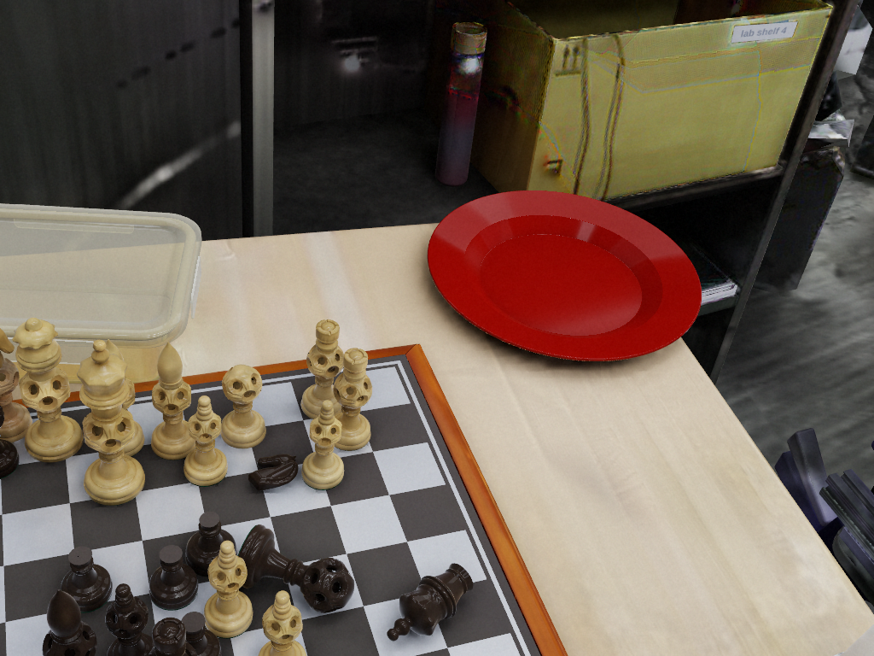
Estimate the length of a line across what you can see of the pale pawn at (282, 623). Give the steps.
Actual size ≈ 2.1 cm
Edges: (262, 623), (301, 623)
Apparent size = 301 − 262 = 39 px
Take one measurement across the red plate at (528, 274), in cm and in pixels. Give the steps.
Actual size ≈ 23.9 cm
Edges: (429, 242), (699, 309)
Apparent size = √((699 − 429)² + (309 − 242)²) = 278 px
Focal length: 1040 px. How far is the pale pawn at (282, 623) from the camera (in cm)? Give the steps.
Depth = focal length × actual size / apparent size = 1040 × 2.1 / 39 = 56.0 cm
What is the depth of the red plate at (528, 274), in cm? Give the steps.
Depth = focal length × actual size / apparent size = 1040 × 23.9 / 278 = 89.4 cm
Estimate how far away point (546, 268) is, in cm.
92.7
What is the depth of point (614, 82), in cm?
140.1
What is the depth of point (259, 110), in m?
1.164
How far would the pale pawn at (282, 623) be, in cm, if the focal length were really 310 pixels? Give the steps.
Depth = focal length × actual size / apparent size = 310 × 2.1 / 39 = 16.7 cm
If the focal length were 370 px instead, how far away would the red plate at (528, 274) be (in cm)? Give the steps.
Depth = focal length × actual size / apparent size = 370 × 23.9 / 278 = 31.8 cm
